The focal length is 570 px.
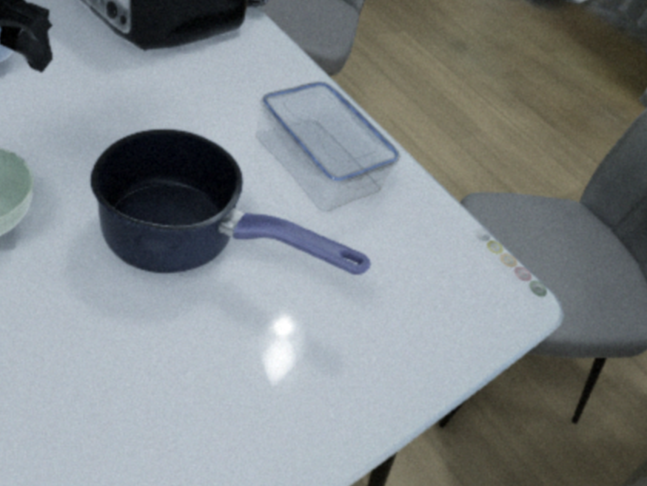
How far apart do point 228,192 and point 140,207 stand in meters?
0.111

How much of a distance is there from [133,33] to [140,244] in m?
0.456

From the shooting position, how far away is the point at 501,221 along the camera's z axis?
1.296 m

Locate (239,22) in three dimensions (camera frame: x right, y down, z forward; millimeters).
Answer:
(-153, -402, 1034)

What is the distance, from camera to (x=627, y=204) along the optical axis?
1332 millimetres

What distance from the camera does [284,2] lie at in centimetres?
173.7

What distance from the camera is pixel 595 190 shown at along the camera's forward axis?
54.34 inches

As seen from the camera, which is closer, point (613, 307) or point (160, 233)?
point (160, 233)

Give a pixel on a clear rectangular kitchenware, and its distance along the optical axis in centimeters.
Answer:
(335, 147), 77.2 centimeters

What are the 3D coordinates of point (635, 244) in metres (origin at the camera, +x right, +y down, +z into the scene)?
(0.746, 0.003, 1.333)

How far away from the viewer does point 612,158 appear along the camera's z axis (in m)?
1.322

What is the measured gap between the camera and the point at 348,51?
1680 millimetres

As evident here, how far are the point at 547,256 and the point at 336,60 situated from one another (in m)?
0.815

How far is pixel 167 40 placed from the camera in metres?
0.946

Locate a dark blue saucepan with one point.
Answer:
[148, 192]

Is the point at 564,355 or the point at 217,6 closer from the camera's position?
the point at 217,6

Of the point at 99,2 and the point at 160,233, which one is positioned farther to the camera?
the point at 99,2

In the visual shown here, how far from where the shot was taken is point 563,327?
1132mm

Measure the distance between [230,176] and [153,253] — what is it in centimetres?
13.5
